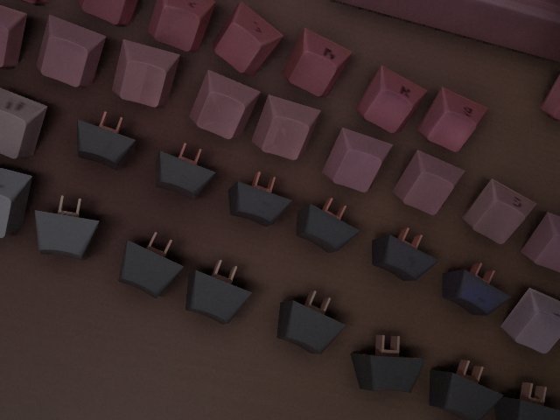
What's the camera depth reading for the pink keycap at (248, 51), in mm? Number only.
272
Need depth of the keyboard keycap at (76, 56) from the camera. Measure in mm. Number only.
254
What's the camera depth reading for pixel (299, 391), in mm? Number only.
259
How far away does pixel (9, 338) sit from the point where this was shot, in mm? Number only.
240
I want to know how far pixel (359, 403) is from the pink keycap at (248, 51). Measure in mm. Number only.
121
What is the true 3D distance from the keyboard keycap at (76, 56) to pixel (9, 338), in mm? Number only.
88
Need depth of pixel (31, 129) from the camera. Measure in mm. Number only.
246
